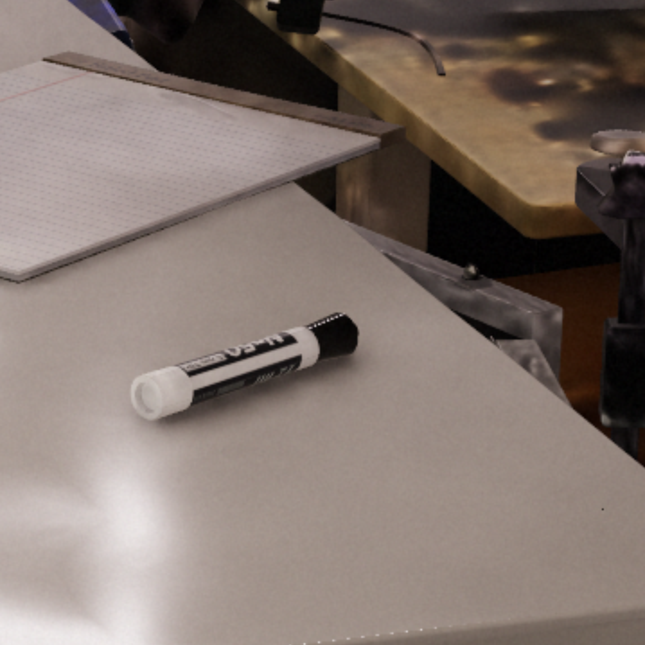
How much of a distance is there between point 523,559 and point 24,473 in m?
0.203

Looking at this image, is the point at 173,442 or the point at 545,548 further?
the point at 173,442

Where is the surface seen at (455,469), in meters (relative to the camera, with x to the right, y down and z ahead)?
(0.052, 0.057, 1.521)

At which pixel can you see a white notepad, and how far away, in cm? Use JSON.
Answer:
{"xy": [90, 159], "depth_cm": 188.0}

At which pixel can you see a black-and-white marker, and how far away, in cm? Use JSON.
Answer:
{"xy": [290, 353], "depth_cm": 160.6}

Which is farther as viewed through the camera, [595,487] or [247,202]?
[247,202]

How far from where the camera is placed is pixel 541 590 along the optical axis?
1407 millimetres

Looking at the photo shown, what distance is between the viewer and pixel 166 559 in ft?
4.677

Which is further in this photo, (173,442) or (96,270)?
(96,270)

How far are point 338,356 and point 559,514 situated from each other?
0.186 m

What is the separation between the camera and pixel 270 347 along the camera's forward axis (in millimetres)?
1600

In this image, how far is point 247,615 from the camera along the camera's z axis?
1.377 meters

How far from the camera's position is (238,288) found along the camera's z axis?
1.721m

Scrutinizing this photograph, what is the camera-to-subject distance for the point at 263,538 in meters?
1.448

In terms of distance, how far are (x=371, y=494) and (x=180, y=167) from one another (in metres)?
0.412

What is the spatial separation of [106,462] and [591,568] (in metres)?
0.206

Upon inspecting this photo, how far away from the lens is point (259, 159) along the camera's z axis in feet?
6.197

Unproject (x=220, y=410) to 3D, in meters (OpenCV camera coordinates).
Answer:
(-0.041, 0.035, 1.575)

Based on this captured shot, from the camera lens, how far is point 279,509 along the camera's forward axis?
1476mm
